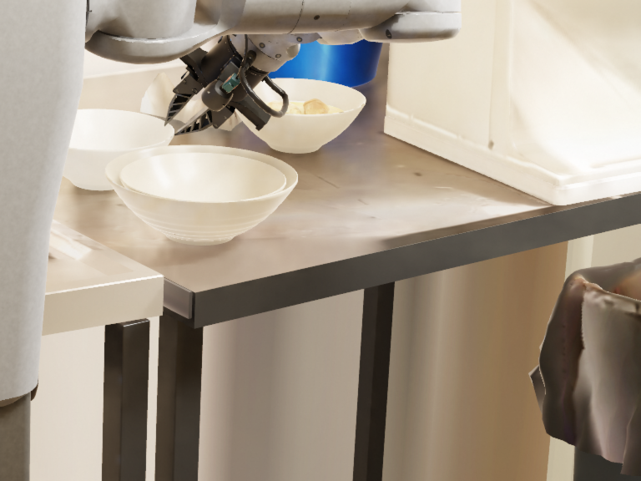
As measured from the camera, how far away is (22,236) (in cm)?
197.1

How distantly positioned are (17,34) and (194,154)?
25.59 inches

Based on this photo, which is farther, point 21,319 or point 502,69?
point 502,69

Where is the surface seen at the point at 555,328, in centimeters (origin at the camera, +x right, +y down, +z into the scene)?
(27.4, 10.3, 260.3)

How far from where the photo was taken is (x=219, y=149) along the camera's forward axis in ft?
8.377

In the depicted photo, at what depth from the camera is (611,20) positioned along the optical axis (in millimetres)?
2761

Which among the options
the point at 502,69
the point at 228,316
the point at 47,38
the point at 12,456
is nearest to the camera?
the point at 47,38

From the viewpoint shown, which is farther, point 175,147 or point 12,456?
point 175,147

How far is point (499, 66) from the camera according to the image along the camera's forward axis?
2.696 metres

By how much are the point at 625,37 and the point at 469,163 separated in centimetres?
25.0

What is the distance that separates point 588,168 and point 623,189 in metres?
0.056

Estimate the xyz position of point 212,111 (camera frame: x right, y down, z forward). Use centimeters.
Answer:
(-12.4, -14.8, 256.6)

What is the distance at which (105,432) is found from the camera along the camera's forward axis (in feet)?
7.792

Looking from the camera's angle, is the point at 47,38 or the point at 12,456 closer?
the point at 47,38

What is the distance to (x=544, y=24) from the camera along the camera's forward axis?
2698mm

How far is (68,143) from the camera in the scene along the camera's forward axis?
1.981 m

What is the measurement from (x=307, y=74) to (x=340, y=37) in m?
0.692

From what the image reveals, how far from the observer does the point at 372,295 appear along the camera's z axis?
11.548 ft

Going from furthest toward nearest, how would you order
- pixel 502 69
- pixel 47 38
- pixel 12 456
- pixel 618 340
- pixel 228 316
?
pixel 502 69, pixel 618 340, pixel 228 316, pixel 12 456, pixel 47 38

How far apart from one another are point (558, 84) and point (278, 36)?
1.431 ft

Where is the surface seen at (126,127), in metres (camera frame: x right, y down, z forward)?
(-0.234, -0.136, 2.693)

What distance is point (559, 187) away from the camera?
2.643 meters

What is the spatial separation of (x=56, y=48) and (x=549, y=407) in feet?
3.062
